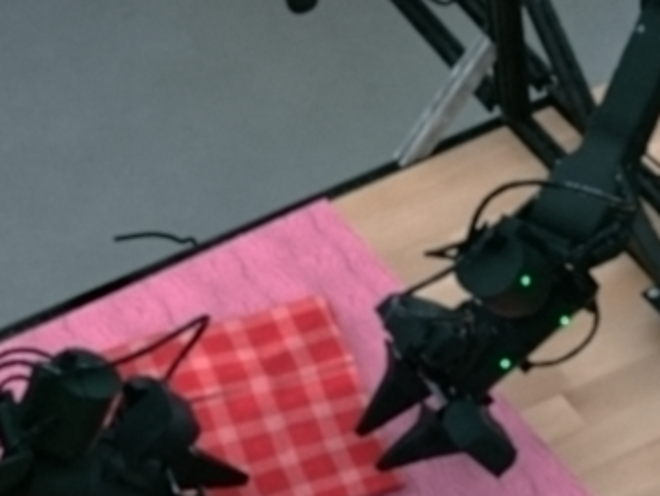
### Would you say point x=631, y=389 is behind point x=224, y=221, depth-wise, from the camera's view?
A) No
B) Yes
A

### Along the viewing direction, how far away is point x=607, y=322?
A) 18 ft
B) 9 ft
B

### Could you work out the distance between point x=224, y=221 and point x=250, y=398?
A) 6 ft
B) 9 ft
A

